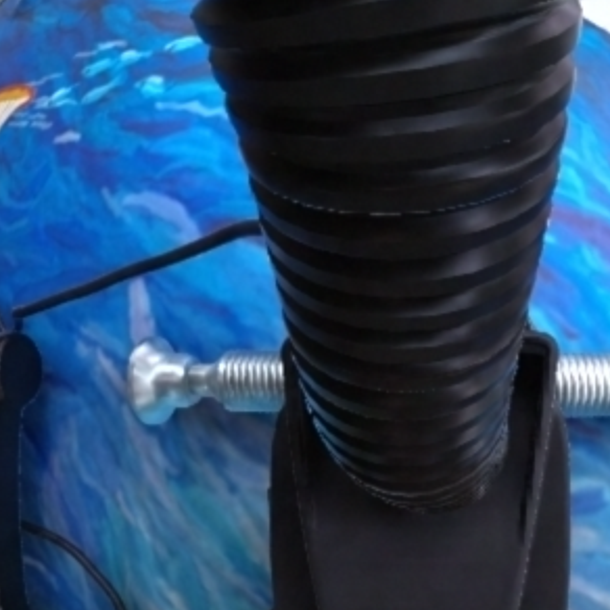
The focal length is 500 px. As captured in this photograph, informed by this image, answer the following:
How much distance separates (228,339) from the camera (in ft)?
0.504

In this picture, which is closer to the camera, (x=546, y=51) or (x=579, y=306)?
(x=546, y=51)

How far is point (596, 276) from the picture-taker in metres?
0.128

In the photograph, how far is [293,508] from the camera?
0.081 metres

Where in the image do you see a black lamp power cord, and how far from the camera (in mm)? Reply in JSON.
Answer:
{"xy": [122, 274], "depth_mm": 130}

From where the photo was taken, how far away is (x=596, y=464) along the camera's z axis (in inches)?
4.52

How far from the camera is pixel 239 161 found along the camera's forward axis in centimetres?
17.0

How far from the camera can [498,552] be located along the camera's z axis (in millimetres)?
59

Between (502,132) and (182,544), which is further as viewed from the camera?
(182,544)

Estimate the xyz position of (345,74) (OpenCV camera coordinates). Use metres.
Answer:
(0.001, -0.009, 0.019)

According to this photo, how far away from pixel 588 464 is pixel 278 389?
0.281 ft

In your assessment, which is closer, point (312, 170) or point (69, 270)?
point (312, 170)

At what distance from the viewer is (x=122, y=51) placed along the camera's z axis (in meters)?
0.207

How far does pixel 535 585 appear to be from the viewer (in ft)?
0.225

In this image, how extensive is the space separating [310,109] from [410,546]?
0.196 feet

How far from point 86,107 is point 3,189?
0.053 metres

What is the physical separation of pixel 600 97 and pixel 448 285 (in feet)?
0.531

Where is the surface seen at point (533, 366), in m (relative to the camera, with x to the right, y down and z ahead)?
(0.032, 0.008, 0.064)
